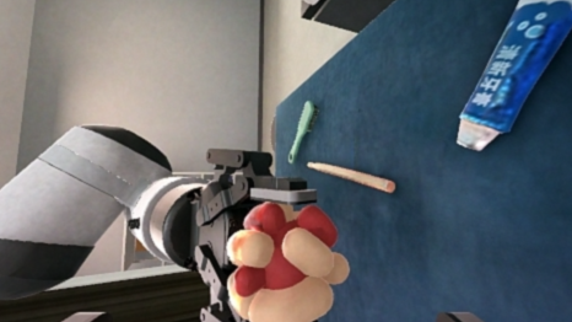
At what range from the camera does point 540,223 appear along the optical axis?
164 mm

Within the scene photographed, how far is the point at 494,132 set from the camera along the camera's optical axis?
17.5 centimetres

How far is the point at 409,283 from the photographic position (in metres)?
0.270

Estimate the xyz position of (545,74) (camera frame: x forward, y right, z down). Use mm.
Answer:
(160, 192, -64)

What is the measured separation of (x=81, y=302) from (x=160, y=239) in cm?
94.6

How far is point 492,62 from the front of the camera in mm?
170

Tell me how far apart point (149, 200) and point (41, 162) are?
0.366ft

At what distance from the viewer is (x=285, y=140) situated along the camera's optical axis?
681 millimetres

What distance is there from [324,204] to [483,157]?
0.290 metres

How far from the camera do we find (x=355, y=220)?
365mm

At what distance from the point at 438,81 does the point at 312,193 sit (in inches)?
8.39

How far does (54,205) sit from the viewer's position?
0.217 metres

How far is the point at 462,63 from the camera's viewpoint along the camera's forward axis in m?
0.214

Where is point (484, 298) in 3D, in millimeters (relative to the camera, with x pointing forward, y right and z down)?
(198, 173, 118)

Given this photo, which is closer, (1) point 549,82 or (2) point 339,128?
(1) point 549,82

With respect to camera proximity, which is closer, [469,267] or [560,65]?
[560,65]

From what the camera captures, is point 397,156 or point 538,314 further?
point 397,156
